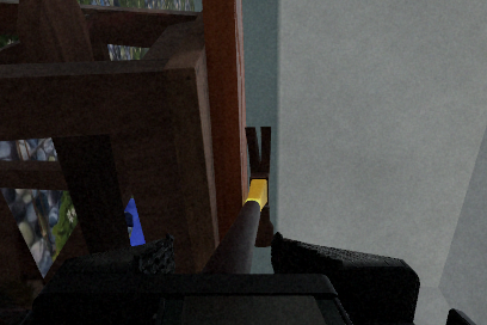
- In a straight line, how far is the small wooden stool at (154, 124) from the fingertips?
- Roughly 3.6 inches.
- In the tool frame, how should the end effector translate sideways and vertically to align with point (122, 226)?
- 4.2 inches to the left, 3.5 inches down.
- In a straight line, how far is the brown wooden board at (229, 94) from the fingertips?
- Roughly 4.6 inches.
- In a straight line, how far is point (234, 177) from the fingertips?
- Roughly 4.1 inches.
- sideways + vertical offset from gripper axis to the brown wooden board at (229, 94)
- 0.3 inches to the right, 2.6 inches up.
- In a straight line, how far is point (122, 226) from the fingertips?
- Roughly 10.4 inches.
